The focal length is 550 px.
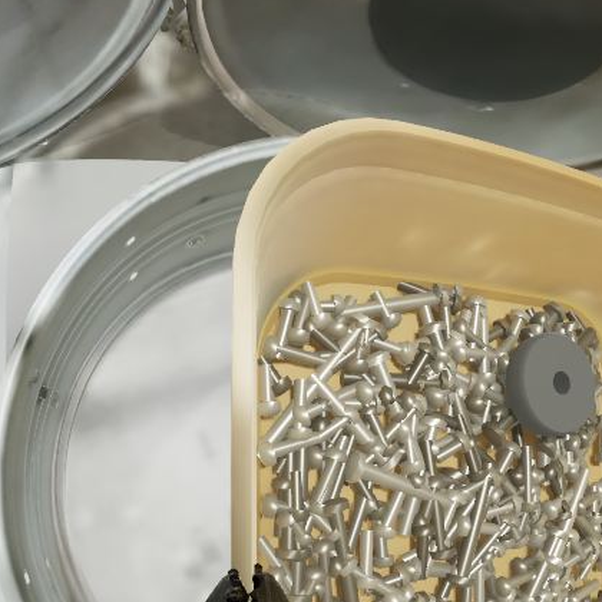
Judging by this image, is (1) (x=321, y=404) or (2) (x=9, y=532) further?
(2) (x=9, y=532)

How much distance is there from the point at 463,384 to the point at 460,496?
32mm

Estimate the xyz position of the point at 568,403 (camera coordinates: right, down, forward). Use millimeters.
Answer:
(79, 26, 148)

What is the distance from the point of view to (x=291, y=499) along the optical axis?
131mm

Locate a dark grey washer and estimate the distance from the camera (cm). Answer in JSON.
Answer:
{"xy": [542, 383], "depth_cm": 14.7}

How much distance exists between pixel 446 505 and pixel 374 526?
0.072 feet

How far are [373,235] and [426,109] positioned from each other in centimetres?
26.7

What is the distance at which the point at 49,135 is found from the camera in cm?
35.3

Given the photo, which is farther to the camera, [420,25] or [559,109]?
[559,109]

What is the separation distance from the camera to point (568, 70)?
0.988 ft

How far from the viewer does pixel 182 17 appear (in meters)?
0.290

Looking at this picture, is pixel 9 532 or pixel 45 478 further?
pixel 45 478

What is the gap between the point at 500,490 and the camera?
0.481 feet

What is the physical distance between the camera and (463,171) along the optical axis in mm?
114

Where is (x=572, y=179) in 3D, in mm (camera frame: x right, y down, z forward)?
(60, -30, 113)

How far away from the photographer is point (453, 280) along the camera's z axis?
0.520ft

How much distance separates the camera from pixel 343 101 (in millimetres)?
362

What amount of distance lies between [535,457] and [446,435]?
0.034 m
